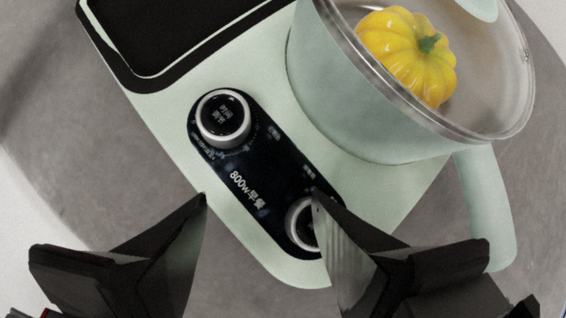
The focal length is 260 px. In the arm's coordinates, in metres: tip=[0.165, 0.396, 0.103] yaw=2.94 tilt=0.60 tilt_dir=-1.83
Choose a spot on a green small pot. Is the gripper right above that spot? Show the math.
Green small pot: pixel (327, 85)
Where the gripper would land: (255, 201)
Error right in the picture ≈ 0.035 m
Error up in the picture ≈ 0.056 m
Picture right, in the arm's axes = (cos(yaw), sin(yaw)) = (cos(2.94), sin(2.94)) = (-0.980, 0.200)
Picture up, in the arm's axes = (-sin(yaw), cos(yaw)) = (-0.200, -0.980)
Move = error right * picture right + error up * picture up = 0.035 * (-0.980, 0.200) + 0.056 * (-0.200, -0.980) = (-0.046, -0.048) m
Goal = tip + move = (0.165, 0.396) + (-0.046, -0.048) = (0.119, 0.348) m
Length of the move = sqrt((-0.046)^2 + (-0.048)^2) = 0.066 m
Lined up (within 0.02 m)? 0.066 >= 0.02, so no
